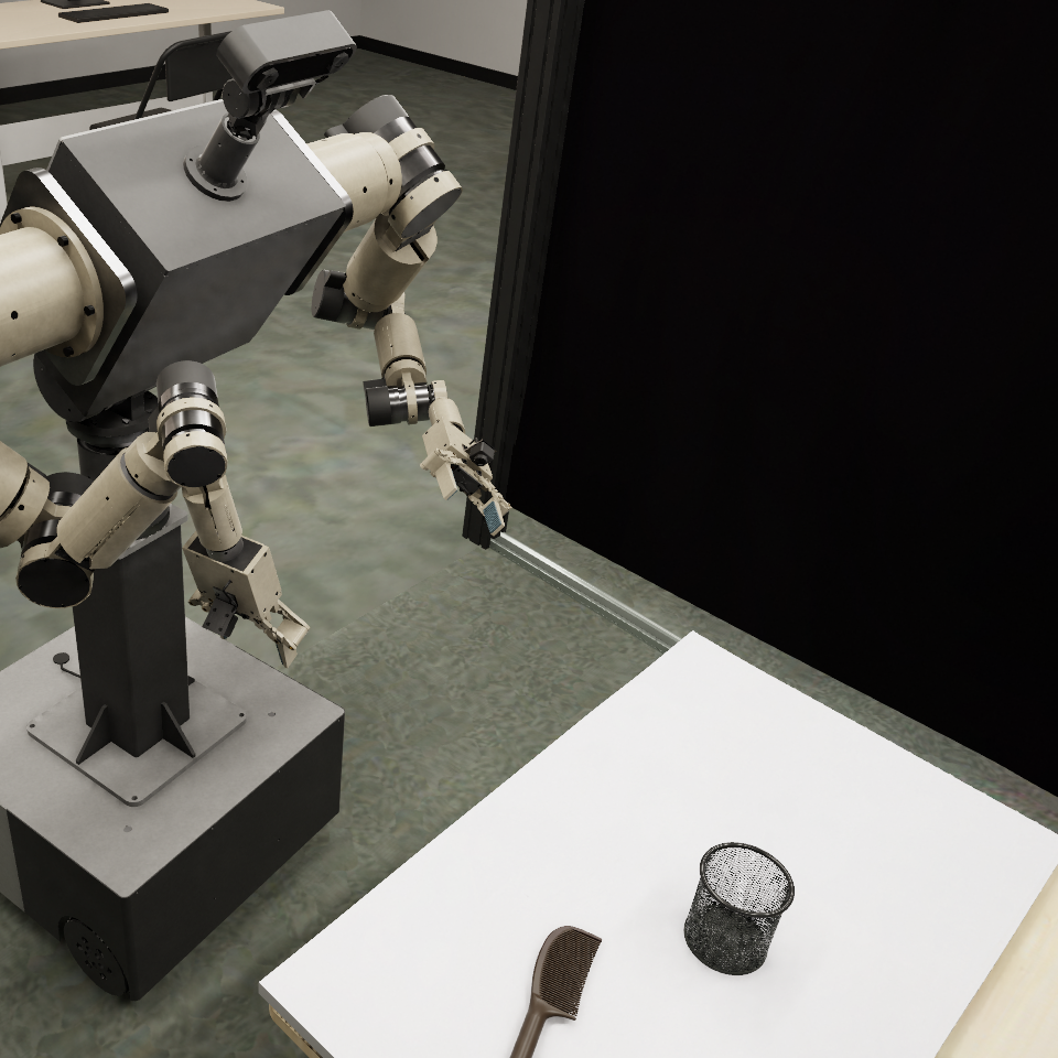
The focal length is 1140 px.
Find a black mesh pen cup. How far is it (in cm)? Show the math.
Position in the image: (741, 953)
Endpoints: (706, 966), (761, 849)
Span in the image = sqrt((761 - 706)^2 + (966 - 849)^2) = 129 px
Actual span ≈ 12.9 cm
Distance from the camera = focal length * actual span / span in the image = 1140 * 12.9 / 129 = 114.0 cm
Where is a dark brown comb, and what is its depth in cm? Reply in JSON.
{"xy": [571, 968], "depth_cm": 112.2}
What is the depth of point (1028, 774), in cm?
210.3
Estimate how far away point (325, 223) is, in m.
1.312
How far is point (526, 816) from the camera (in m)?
1.291
